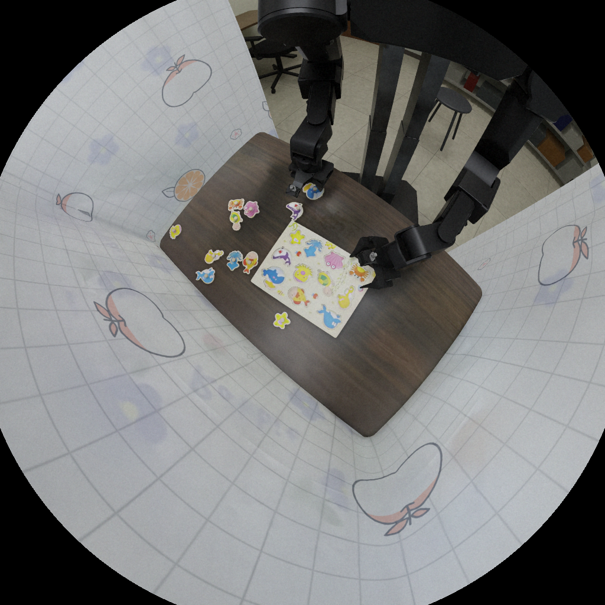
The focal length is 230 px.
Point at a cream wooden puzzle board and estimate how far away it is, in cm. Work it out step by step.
Location: (328, 301)
Edges: (271, 249), (357, 305)
Span in the image = √((357 − 271)² + (305 − 249)²) = 103 px
Actual span ≈ 29.6 cm
Distance = focal length × actual span ÷ span in the image = 230 × 29.6 ÷ 103 = 66.1 cm
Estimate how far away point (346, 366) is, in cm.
61.1
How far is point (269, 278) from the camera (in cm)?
65.1
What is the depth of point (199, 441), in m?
0.244
